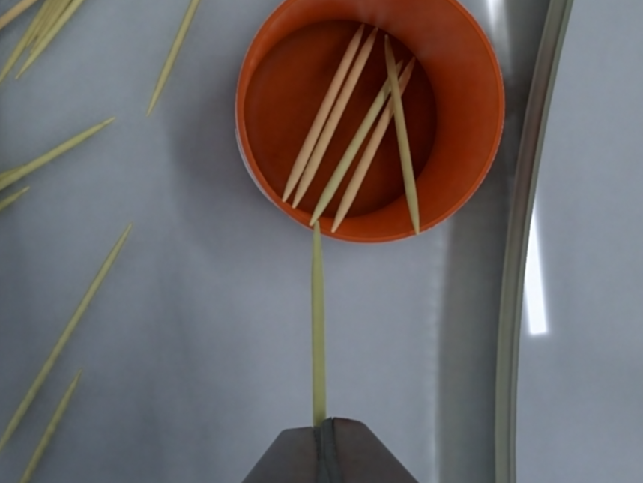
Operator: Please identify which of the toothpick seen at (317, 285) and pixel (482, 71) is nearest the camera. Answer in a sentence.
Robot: Comparing how far the toothpick seen at (317, 285) and pixel (482, 71) are from the camera, the nearer is the toothpick seen at (317, 285).
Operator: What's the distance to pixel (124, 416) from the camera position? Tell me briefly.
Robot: The camera sees pixel (124, 416) at a depth of 20.1 centimetres.
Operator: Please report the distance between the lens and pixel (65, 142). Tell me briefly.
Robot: The camera depth at pixel (65, 142) is 19.1 centimetres.
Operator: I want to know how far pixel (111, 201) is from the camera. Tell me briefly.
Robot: The camera depth at pixel (111, 201) is 19.7 centimetres.
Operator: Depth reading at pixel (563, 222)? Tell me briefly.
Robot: The z-distance from the camera to pixel (563, 222) is 17.8 centimetres.
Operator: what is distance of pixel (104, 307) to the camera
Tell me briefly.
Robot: Pixel (104, 307) appears at a camera distance of 19.9 centimetres.
